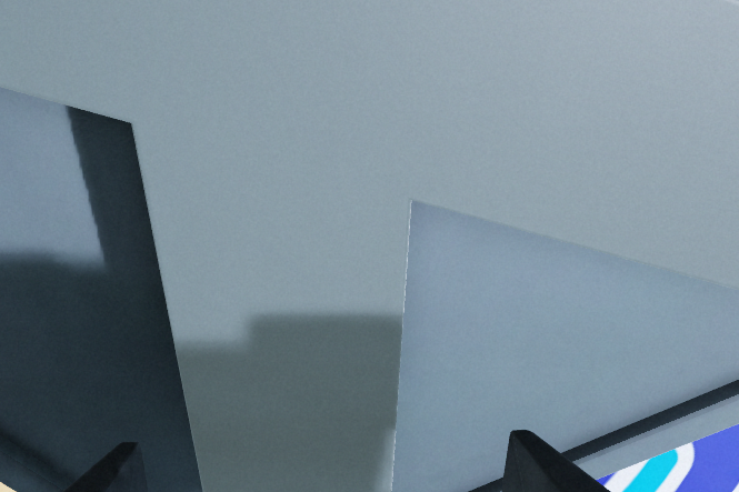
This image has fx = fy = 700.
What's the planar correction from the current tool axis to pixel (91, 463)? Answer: Left: 53 millimetres and down: 35 millimetres.
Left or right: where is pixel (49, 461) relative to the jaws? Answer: Left.
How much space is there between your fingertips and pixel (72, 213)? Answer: About 60 millimetres.
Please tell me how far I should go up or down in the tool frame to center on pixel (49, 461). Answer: Down: 34 millimetres.
